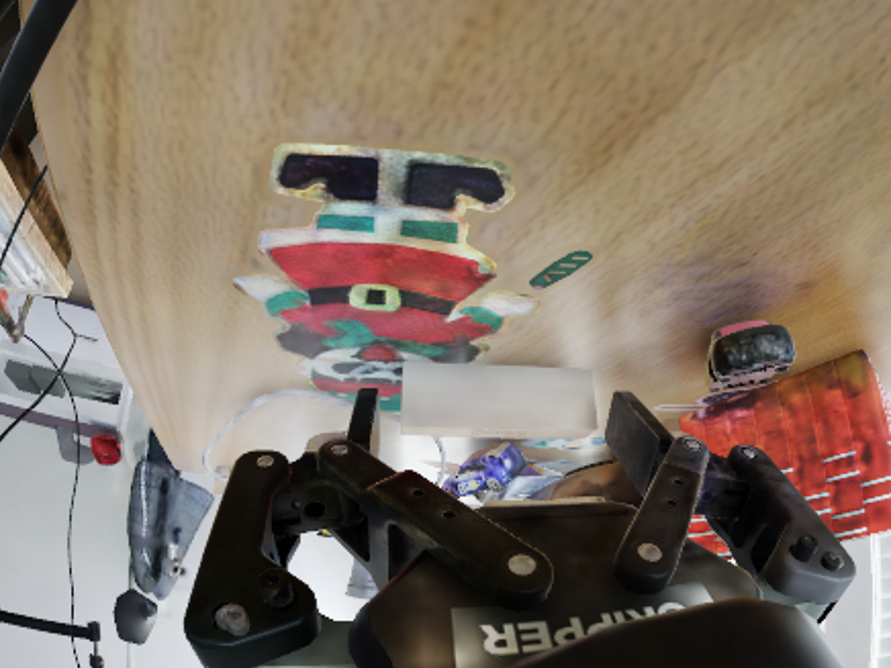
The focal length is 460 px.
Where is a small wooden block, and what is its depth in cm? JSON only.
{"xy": [454, 389], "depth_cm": 17.1}
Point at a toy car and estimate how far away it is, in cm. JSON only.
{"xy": [485, 466], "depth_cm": 27.9}
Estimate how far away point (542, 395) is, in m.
0.172
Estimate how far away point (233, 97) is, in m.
0.066
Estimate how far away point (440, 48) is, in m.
0.059
